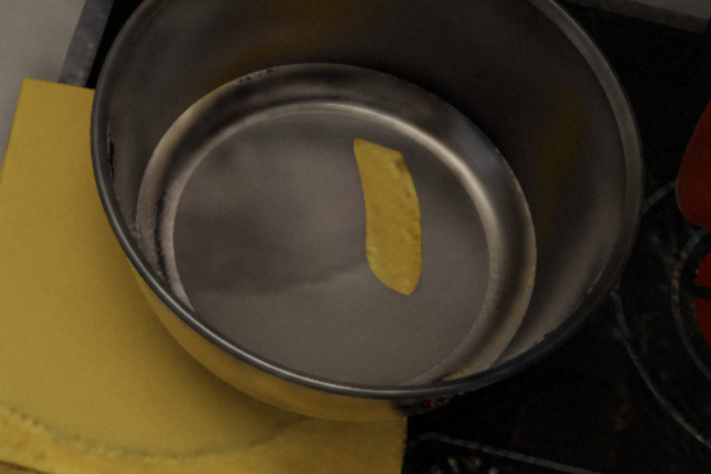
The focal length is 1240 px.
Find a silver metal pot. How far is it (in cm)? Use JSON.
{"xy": [285, 286], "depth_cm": 29.4}
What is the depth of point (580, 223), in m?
0.282
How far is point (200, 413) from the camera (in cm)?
27.9
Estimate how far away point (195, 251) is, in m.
0.295
